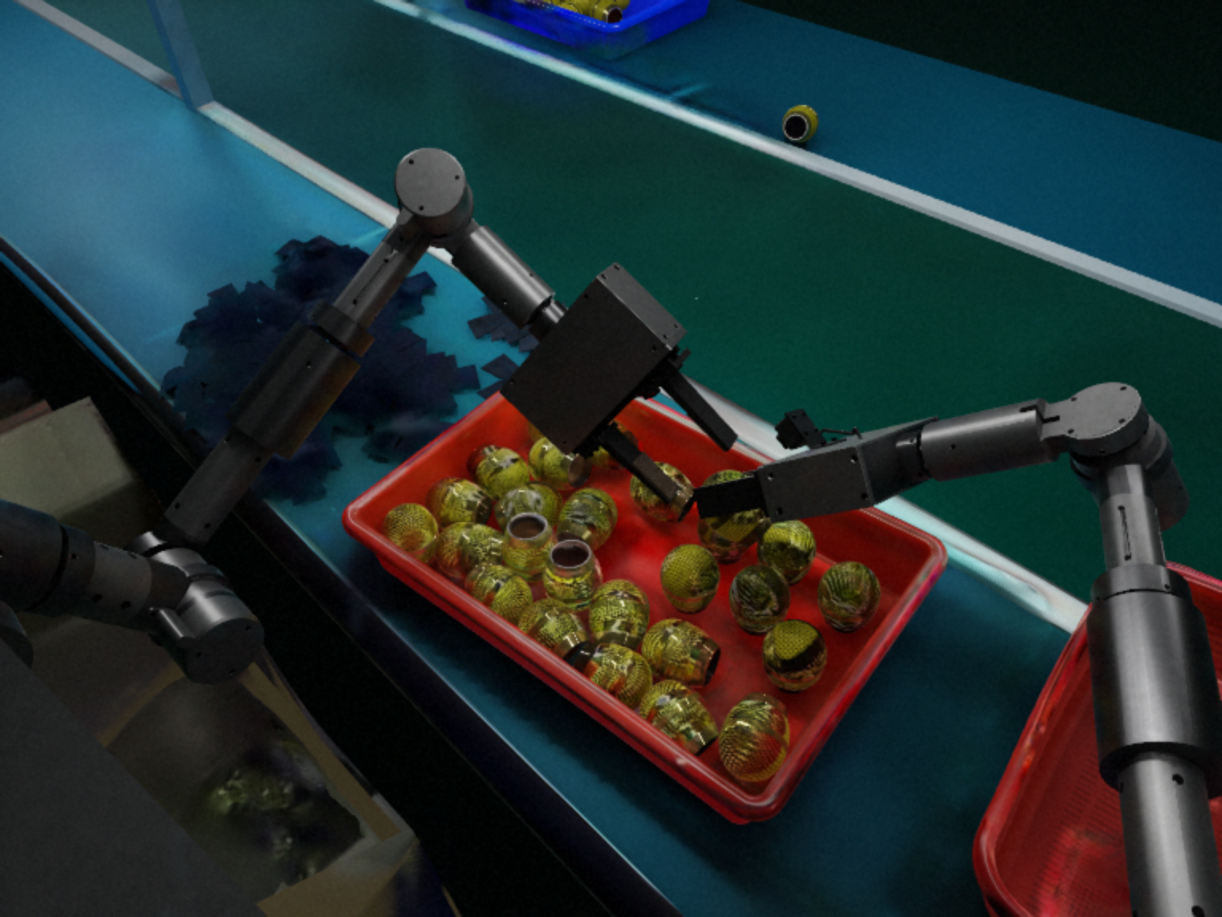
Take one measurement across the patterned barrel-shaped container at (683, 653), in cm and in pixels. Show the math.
Actual size ≈ 7.1 cm
Endpoints: (643, 643), (719, 662)
Apparent size = √((719 - 643)² + (662 - 643)²) = 78 px
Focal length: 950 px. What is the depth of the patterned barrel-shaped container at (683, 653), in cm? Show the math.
Distance = focal length × actual size / apparent size = 950 × 7.1 / 78 = 86.5 cm
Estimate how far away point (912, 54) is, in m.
1.694
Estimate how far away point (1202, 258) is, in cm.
122.5
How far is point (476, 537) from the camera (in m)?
0.895
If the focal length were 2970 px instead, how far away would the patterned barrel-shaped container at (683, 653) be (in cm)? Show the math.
Distance = focal length × actual size / apparent size = 2970 × 7.1 / 78 = 270.3 cm
